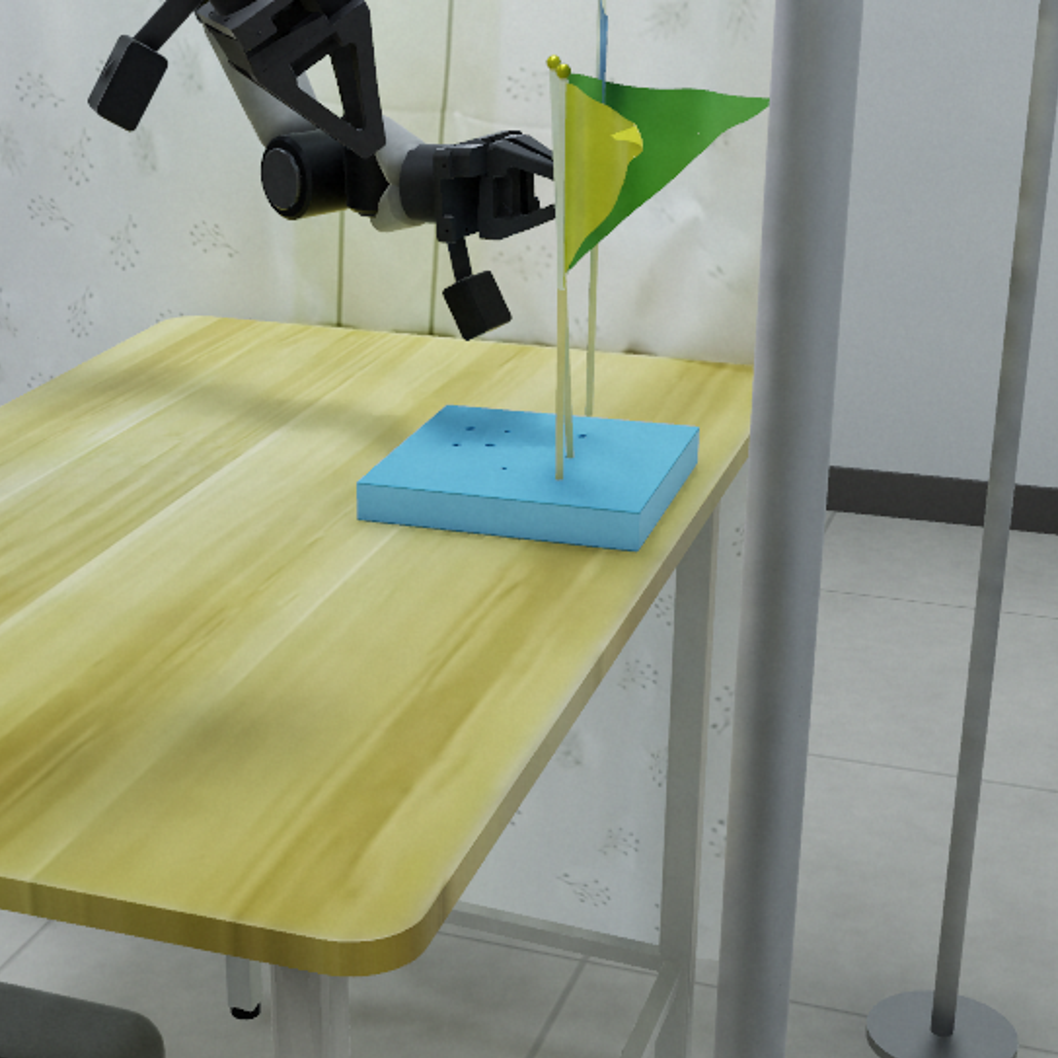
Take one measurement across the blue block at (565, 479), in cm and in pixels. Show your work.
Physical size ≈ 21.0 cm
Edges: (378, 463), (679, 490)
Size in pixels = √((679 - 378)² + (490 - 463)²) = 302 px
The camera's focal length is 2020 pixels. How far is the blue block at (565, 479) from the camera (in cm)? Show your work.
Distance = focal length · physical size / size in pixels = 2020 · 21.0 / 302 = 140.5 cm
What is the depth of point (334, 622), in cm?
122.1
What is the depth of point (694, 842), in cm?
182.8
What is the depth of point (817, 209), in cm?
54.4
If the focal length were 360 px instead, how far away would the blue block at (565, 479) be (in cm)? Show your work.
Distance = focal length · physical size / size in pixels = 360 · 21.0 / 302 = 25.0 cm
